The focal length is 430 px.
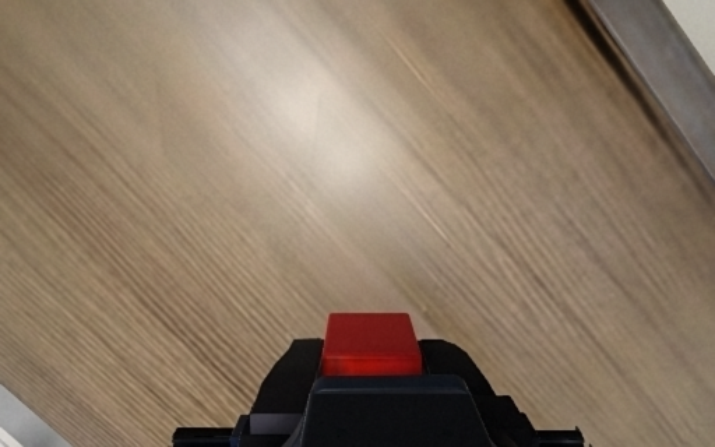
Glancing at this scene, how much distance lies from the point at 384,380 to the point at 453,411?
0.041 feet

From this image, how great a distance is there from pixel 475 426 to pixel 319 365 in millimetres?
63

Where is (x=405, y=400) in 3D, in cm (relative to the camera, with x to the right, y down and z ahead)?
(0.8, 2.9, 7.1)

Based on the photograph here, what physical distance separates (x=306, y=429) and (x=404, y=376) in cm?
2.0

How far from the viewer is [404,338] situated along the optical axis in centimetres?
13.4

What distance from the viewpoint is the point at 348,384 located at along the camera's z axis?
74 millimetres

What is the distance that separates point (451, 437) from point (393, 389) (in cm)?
1.3

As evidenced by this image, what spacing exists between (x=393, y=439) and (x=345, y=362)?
64 mm

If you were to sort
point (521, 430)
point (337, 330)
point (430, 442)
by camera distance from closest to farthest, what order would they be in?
point (430, 442)
point (521, 430)
point (337, 330)

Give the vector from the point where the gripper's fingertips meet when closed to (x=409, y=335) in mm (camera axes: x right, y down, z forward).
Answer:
(12, -14, -8)

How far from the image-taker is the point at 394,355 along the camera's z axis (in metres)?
0.125

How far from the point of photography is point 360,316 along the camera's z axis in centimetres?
15.1

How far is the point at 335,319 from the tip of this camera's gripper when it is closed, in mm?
20

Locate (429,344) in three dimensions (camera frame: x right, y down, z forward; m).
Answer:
(0.023, 0.039, 0.138)

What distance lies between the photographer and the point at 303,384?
105 millimetres

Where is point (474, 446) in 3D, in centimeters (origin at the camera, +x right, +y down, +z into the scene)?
(1.6, 3.1, 6.0)

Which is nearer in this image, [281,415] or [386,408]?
[386,408]

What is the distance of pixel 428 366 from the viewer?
0.123m

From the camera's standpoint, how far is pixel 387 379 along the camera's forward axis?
7.5cm

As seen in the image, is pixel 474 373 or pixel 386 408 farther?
pixel 474 373

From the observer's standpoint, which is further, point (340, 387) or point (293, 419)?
point (293, 419)

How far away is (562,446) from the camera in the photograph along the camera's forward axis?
10.4 cm

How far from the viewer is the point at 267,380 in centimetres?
10.7

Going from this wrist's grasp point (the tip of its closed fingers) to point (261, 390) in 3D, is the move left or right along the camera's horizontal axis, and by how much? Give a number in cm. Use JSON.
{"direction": "left", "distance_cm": 2.7}

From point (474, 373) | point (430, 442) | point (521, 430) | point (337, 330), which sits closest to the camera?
point (430, 442)
